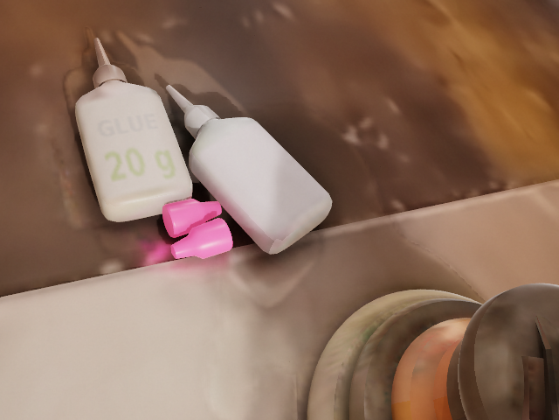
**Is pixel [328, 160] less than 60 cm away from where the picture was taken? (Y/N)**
Y.

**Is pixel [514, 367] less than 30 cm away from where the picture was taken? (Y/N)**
Y.

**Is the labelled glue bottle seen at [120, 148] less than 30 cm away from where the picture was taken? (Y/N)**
Y.

